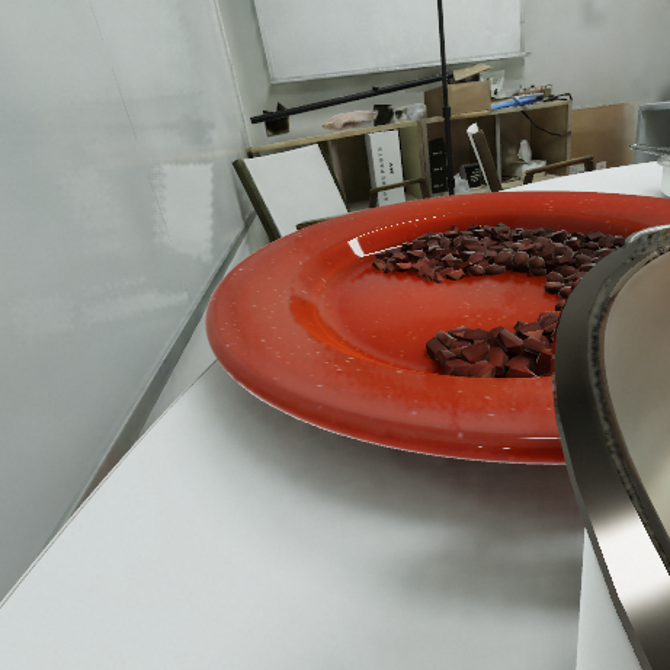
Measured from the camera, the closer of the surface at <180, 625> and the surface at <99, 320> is the surface at <180, 625>.
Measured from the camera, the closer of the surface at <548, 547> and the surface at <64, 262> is the surface at <548, 547>.
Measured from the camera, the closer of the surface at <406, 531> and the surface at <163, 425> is the surface at <406, 531>.
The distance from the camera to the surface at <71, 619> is 9.7 cm.
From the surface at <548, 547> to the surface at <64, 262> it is 40.8 cm.
